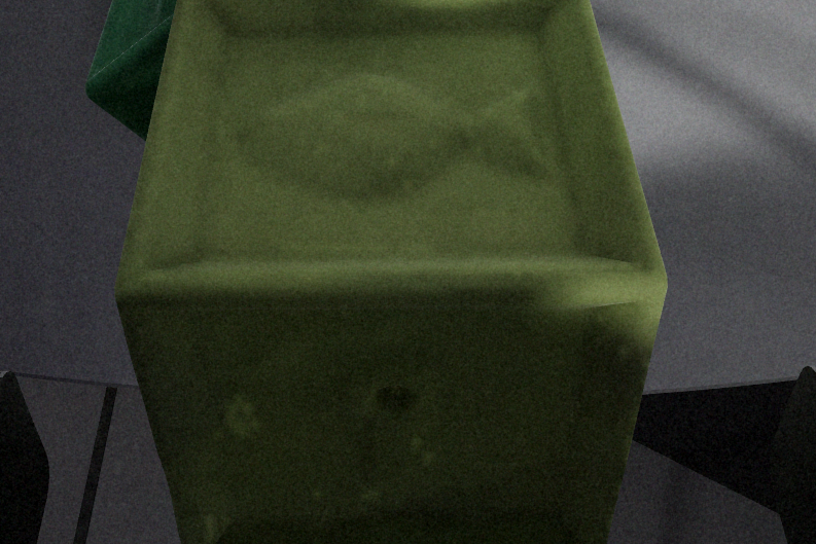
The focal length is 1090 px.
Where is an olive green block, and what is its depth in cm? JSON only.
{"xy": [335, 176], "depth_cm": 11.8}
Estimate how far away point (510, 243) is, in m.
0.112
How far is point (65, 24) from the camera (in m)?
0.213
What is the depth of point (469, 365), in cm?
11.7
